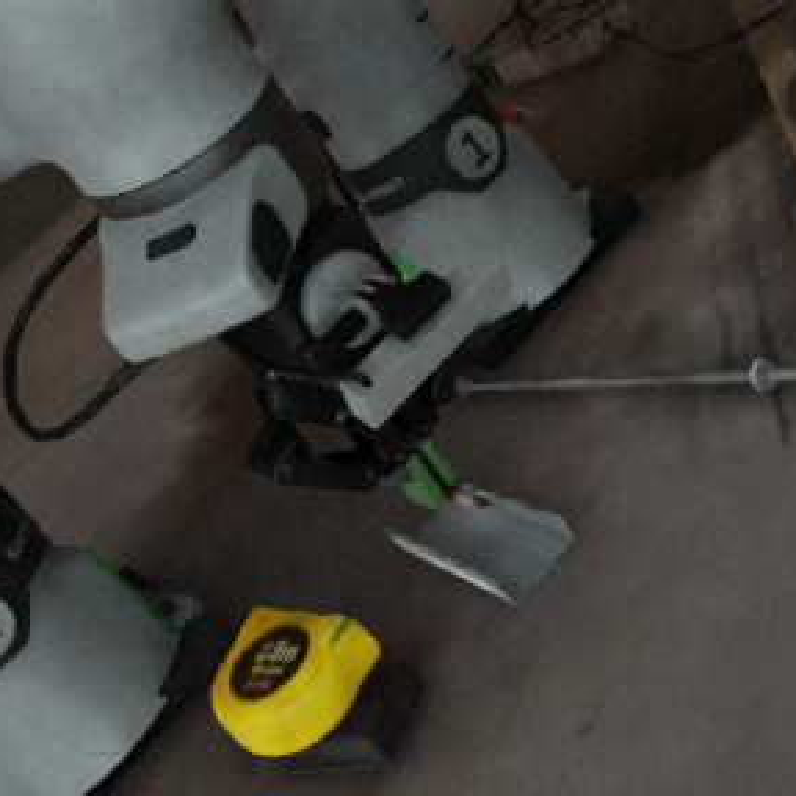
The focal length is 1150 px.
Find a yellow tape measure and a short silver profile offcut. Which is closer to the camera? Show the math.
Yellow tape measure: pixel (261, 689), depth ≈ 52.4 cm
Short silver profile offcut: pixel (501, 532), depth ≈ 62.3 cm
Compare the depths: 52.4 < 62.3
Closer: yellow tape measure
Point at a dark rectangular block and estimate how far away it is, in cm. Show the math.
Position in the image: (377, 731)
Edges: (318, 770), (422, 679)
Size in the image = √((422 − 318)² + (770 − 679)²) = 138 px
Real size ≈ 6.6 cm
Distance = focal length × real size ÷ size in the image = 1150 × 6.6 ÷ 138 = 55.0 cm
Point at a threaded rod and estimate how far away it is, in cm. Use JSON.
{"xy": [766, 371], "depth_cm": 57.3}
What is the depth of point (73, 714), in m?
0.64
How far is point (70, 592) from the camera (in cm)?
66.4
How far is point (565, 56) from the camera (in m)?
1.25
